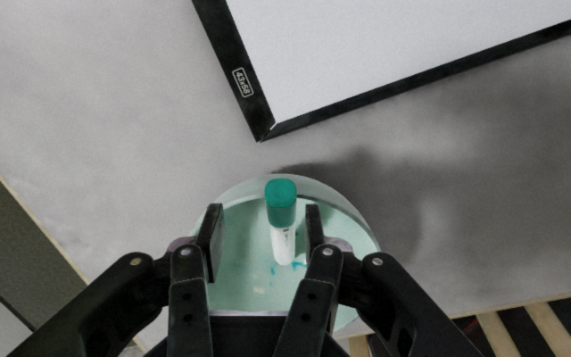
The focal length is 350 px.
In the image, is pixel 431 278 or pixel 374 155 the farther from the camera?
pixel 431 278

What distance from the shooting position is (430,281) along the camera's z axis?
1.202ft

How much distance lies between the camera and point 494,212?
0.321 metres

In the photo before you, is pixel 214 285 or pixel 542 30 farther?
pixel 214 285

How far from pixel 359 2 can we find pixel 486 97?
126 mm

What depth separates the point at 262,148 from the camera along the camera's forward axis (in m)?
0.291

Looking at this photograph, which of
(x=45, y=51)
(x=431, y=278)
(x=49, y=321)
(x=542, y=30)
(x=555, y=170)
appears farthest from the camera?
(x=431, y=278)

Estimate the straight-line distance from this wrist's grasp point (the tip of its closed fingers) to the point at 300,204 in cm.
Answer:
12.4

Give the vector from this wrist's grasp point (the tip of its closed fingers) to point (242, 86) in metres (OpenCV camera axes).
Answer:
(-0.019, -0.085, 0.059)

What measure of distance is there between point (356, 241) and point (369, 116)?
0.103 m

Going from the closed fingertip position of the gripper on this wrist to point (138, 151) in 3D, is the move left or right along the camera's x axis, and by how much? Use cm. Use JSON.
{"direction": "left", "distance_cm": 11.1}

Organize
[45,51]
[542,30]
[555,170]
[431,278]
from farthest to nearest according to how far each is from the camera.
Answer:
[431,278] > [555,170] > [45,51] > [542,30]

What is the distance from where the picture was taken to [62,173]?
0.306m

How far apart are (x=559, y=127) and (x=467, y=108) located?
0.078 m

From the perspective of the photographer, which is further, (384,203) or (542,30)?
(384,203)

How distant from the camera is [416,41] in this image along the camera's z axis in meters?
0.233

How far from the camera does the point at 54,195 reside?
318mm

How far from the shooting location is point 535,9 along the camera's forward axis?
0.223 m

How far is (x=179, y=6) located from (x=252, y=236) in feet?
0.641

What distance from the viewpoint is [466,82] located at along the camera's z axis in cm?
26.2

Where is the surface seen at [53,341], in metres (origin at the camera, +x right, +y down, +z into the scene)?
(-0.068, 0.048, 0.104)

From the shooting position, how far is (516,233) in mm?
333

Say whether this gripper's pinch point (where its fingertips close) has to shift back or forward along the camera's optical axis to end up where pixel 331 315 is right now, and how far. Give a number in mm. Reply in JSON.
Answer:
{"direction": "back", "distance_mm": 68}

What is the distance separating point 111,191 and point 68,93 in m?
0.089

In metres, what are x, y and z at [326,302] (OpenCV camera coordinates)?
(0.013, 0.039, 0.112)

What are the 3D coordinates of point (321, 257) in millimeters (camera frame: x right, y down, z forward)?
(14, 31, 139)

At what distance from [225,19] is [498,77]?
0.655 feet
